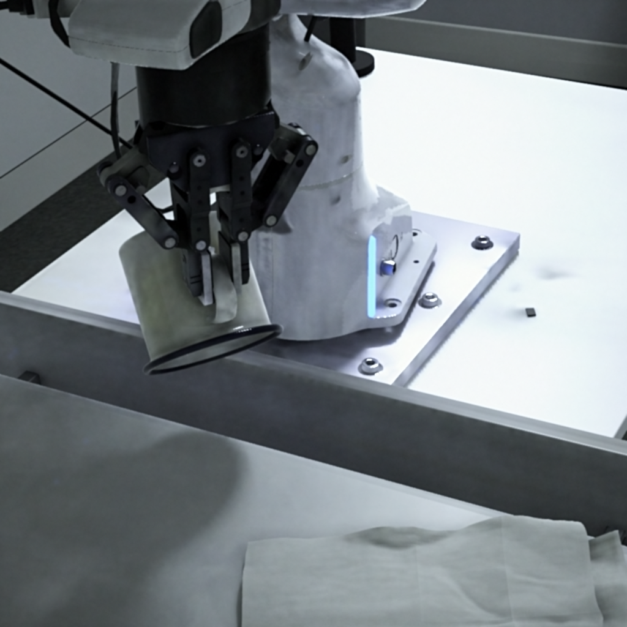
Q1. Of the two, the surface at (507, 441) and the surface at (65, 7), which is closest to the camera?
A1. surface at (65, 7)

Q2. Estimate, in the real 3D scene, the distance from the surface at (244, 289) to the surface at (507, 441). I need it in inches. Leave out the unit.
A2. 10.4

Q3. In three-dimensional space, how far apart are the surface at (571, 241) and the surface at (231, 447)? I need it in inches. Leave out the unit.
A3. 24.7

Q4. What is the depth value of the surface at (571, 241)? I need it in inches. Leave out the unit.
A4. 56.8

